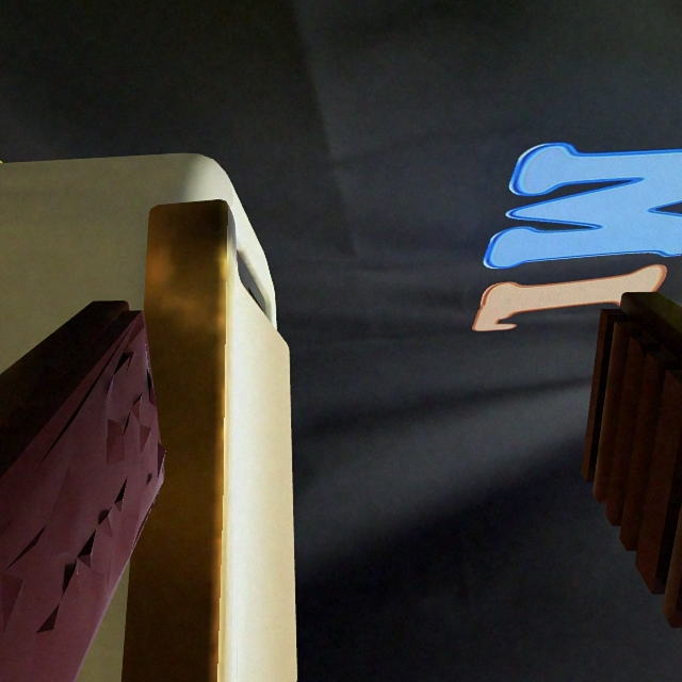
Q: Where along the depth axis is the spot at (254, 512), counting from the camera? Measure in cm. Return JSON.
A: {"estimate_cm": 17.0}
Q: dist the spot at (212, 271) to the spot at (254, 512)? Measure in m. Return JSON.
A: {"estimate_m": 0.064}
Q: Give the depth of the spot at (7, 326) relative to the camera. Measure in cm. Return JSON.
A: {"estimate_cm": 18.0}
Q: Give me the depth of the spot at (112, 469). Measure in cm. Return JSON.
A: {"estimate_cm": 6.4}
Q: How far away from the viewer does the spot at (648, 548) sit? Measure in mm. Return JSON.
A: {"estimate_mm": 63}
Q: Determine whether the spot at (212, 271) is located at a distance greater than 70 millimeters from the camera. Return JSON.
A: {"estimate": true}
